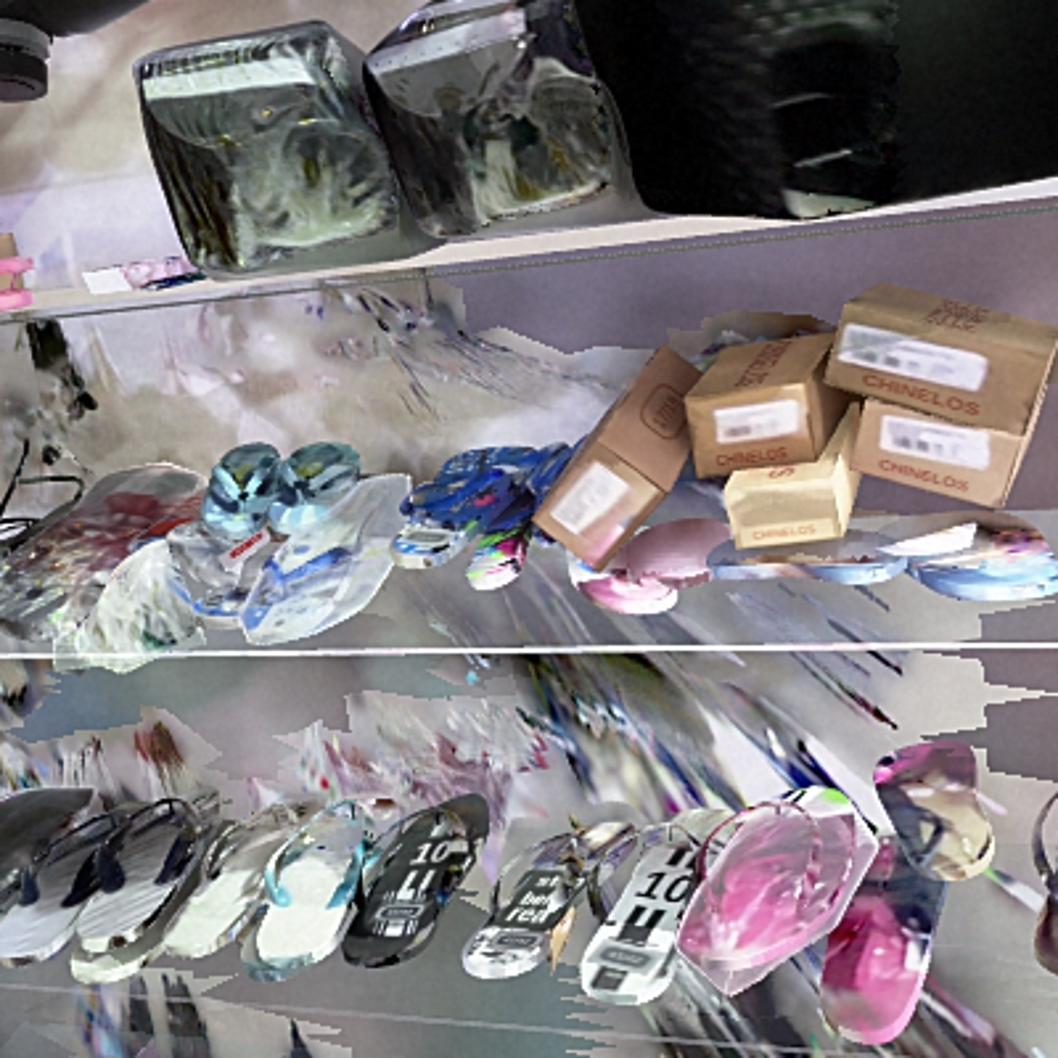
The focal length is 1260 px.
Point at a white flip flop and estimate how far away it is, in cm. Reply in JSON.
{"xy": [313, 932], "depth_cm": 111.4}
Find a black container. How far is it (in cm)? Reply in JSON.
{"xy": [837, 46], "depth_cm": 79.8}
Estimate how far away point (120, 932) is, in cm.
113.8
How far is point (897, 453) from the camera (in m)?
0.931
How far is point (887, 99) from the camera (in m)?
0.800
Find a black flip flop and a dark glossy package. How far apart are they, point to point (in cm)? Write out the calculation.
Black flip flop: pixel (376, 937), depth ~ 110.0 cm
Dark glossy package: pixel (310, 157), depth ~ 96.3 cm
Offset across the image ~ 65.1 cm
Depth offset = 110.0 - 96.3 = 13.7 cm
Straight-line distance = sqrt(offset across the image**2 + depth offset**2) = sqrt(65.1**2 + 13.7**2) = 66.5 cm
